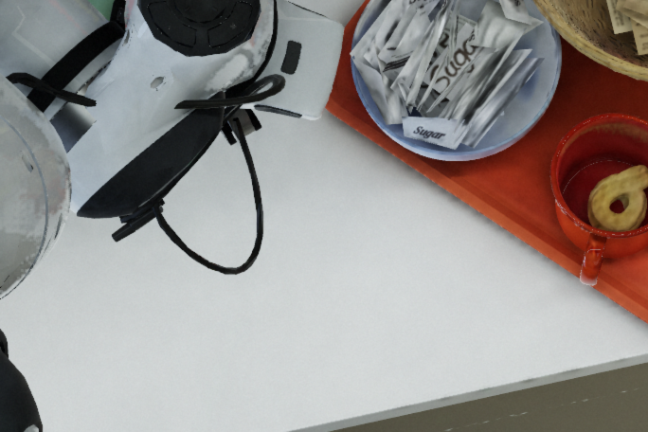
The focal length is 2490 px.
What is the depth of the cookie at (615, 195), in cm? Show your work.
Real span ≈ 4.1 cm
Edges: (591, 192), (647, 201)
Apparent span = √((647 - 591)² + (201 - 192)²) = 57 px
Distance = focal length × real span / apparent span = 2490 × 4.1 / 57 = 179.1 cm
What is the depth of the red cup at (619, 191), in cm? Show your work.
Real span ≈ 10.6 cm
Edges: (593, 116), (641, 250)
Apparent span = √((641 - 593)² + (250 - 116)²) = 142 px
Distance = focal length × real span / apparent span = 2490 × 10.6 / 142 = 185.9 cm
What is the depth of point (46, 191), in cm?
120.8
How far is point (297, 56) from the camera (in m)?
1.556
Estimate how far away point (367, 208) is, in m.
1.808
